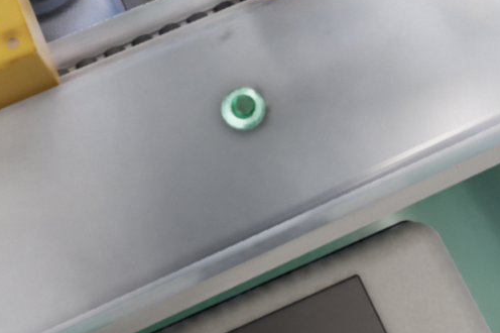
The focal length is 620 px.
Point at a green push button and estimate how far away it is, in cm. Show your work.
Pixel: (247, 107)
Endpoints: (221, 108), (265, 108)
Size in pixels = 265 - 221 = 44 px
Physical size ≈ 2.0 cm
Depth = focal length · physical size / size in pixels = 620 · 2.0 / 44 = 28.2 cm
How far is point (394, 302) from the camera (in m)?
0.824
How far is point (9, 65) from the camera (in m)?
0.270
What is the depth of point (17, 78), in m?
0.283
